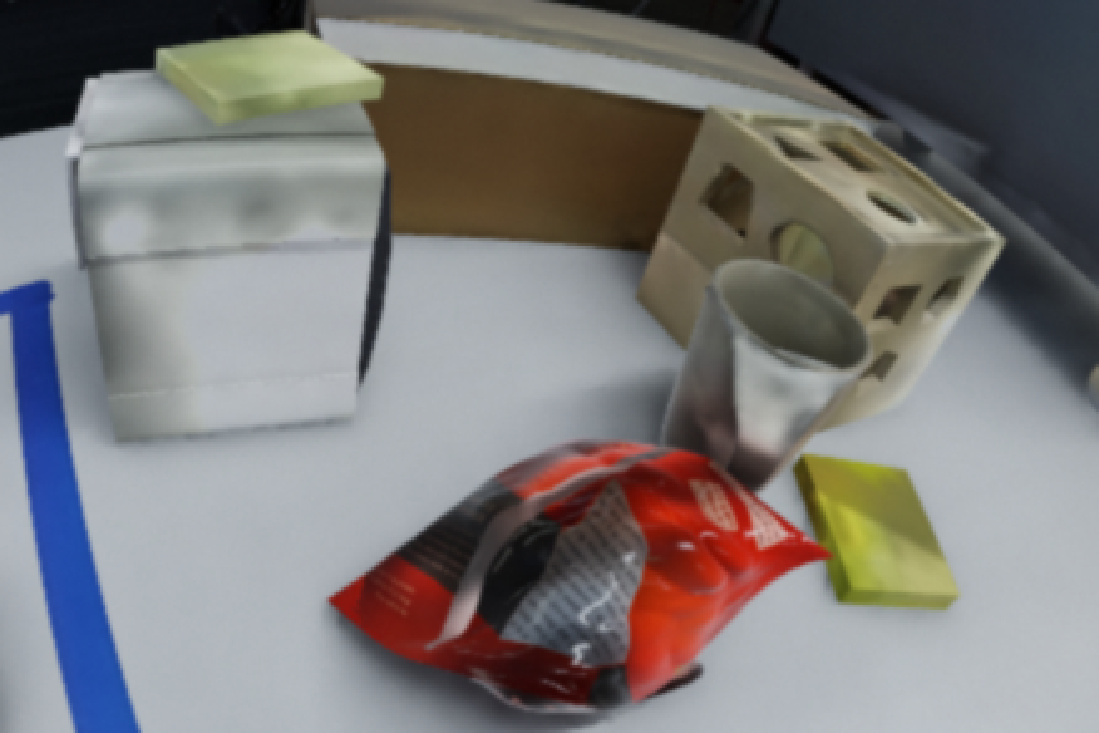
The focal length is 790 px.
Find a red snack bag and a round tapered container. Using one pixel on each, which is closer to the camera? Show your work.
Red snack bag: pixel (598, 613), depth: about 24.2 cm
Round tapered container: pixel (794, 335), depth: about 37.2 cm
Comparison: 24.2 < 37.2
Answer: red snack bag
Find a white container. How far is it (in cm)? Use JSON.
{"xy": [189, 289], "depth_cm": 29.2}
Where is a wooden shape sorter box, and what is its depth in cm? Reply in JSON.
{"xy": [917, 307], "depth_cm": 38.3}
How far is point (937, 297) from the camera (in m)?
0.427
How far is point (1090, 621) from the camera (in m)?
0.381
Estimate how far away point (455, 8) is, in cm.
45.8
